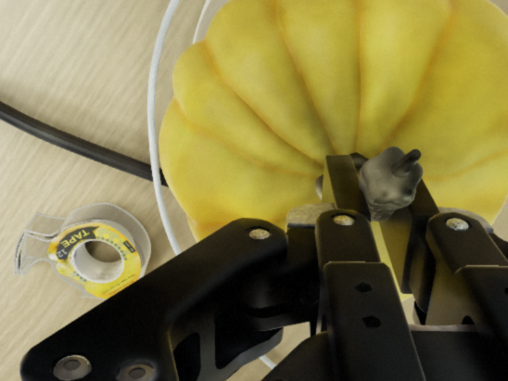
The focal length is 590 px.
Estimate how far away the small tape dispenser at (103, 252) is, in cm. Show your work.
Real span ~ 7.0 cm
Endpoints: (25, 227), (146, 266)
Apparent span = sqrt((146 - 25)**2 + (266 - 227)**2) = 127 px
Depth = focal length * real span / apparent span = 590 * 7.0 / 127 = 32.5 cm
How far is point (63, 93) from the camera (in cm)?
31.2
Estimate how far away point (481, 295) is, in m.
0.10
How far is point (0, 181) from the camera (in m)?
0.34
